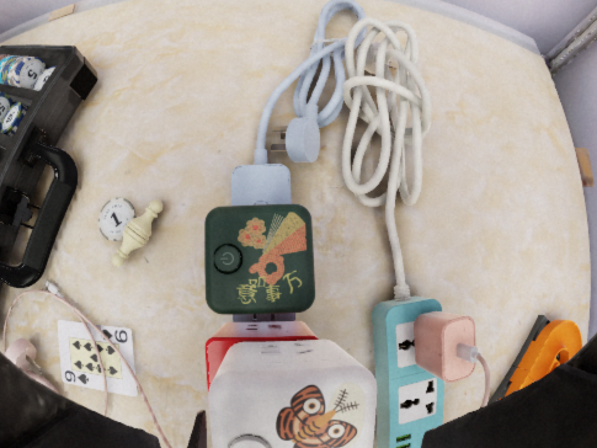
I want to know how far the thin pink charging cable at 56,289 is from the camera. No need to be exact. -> Close to 21 cm.
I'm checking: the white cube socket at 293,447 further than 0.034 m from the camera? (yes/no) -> Yes.
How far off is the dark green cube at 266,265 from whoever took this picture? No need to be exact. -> About 15 cm.
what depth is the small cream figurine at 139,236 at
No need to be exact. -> Around 21 cm.
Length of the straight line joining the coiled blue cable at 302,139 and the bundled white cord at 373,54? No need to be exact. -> The distance is about 12 cm.
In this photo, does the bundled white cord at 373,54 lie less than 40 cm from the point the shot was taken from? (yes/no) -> Yes.
